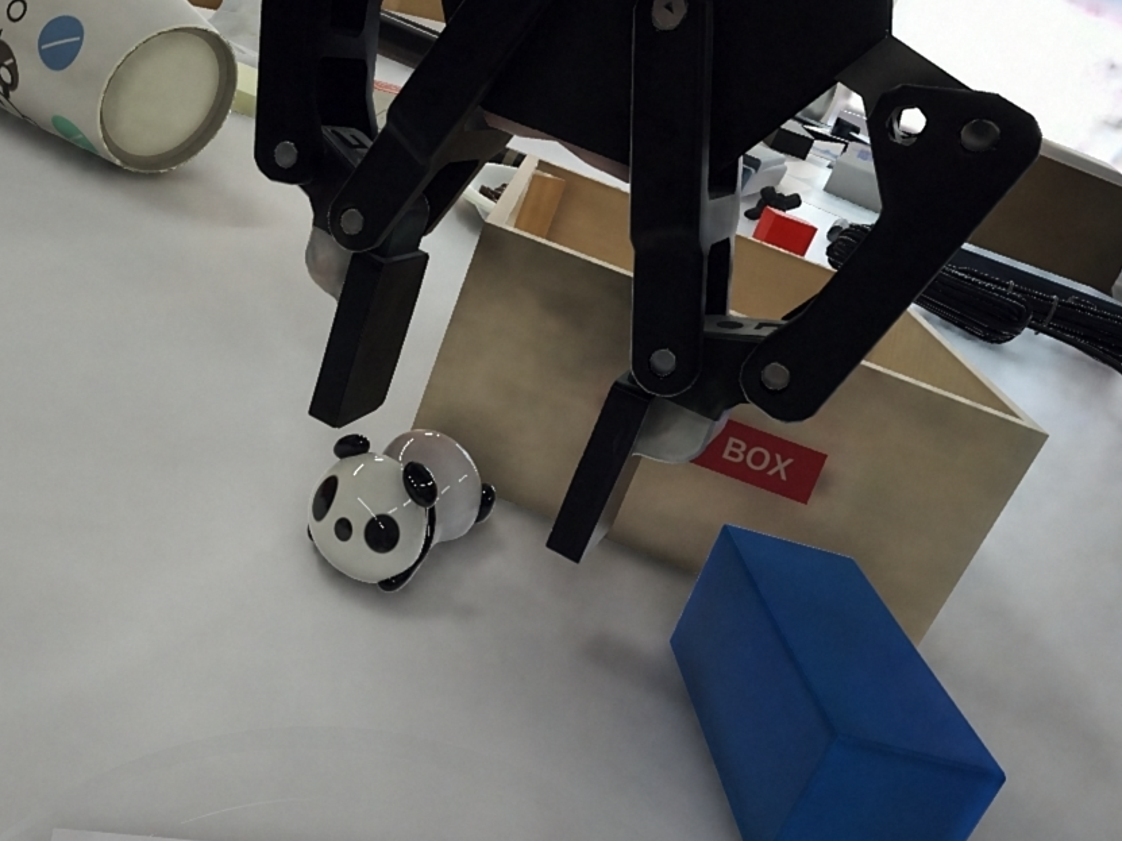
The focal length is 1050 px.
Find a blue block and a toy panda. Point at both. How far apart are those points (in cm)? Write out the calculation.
Blue block: pixel (767, 693), depth ~ 17.5 cm
Toy panda: pixel (354, 525), depth ~ 19.3 cm
Gap in the image plane ~ 7.5 cm
Depth gap = 19.3 - 17.5 = 1.8 cm
Straight-line distance = sqrt(gap in the image plane**2 + depth gap**2) = sqrt(7.5**2 + 1.8**2) = 7.7 cm
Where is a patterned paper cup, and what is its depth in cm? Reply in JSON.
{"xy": [61, 10], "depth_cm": 36.4}
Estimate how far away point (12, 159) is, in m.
0.360
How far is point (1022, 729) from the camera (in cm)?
23.7
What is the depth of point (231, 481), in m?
0.220
